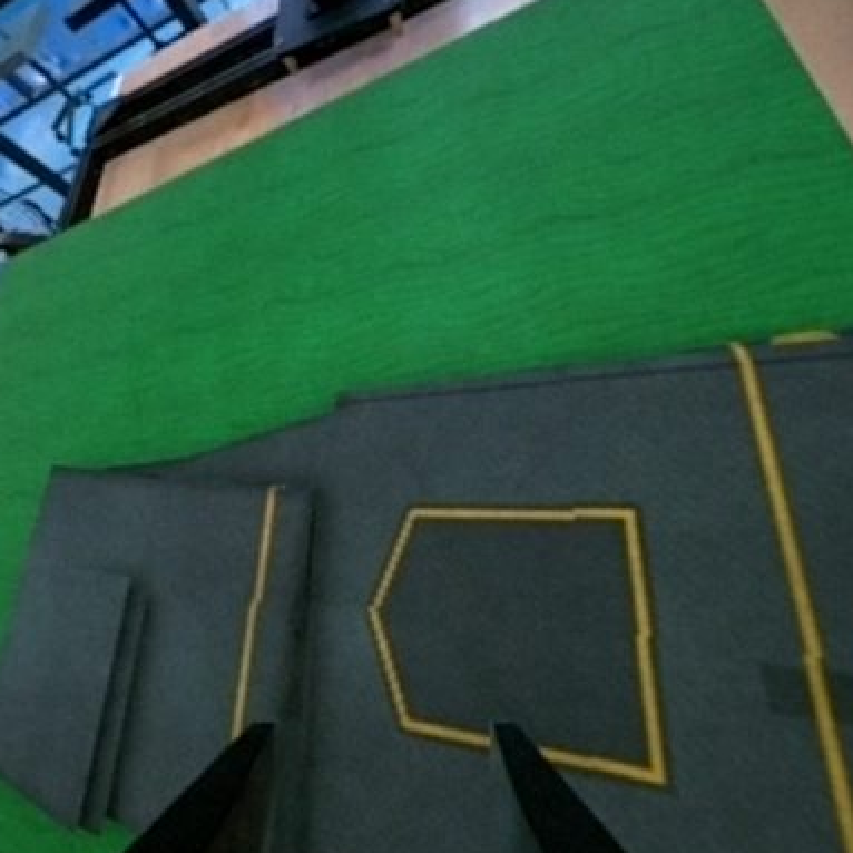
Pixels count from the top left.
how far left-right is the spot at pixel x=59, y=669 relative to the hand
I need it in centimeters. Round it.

Looks like 13 centimeters left.

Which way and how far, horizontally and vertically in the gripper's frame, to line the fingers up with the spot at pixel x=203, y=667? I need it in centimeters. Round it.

It's 6 centimeters left and 4 centimeters down in the gripper's frame.

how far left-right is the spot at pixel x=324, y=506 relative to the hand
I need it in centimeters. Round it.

Looks like 2 centimeters left.

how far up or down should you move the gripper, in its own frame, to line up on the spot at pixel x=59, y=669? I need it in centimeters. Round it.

The up/down offset of the spot at pixel x=59, y=669 from the tool axis, in gripper coordinates, is 5 centimeters down.

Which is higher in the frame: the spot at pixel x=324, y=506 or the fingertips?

The spot at pixel x=324, y=506 is higher in the frame.

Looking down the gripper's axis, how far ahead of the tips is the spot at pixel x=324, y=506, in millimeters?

About 78 millimeters.

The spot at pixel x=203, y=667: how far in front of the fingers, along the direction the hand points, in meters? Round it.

Something like 0.07 meters.

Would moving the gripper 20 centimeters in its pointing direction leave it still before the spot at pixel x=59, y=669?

No.

